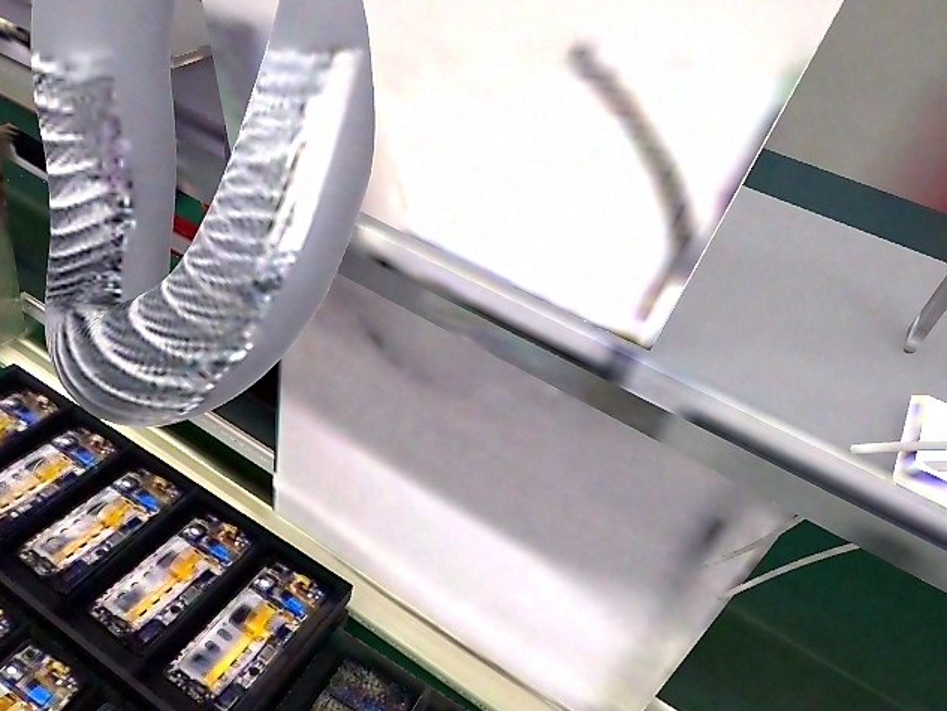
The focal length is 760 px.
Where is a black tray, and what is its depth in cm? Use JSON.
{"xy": [65, 609], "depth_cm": 68.6}
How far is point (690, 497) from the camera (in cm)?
50.4
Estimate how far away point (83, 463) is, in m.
0.82
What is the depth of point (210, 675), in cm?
67.3
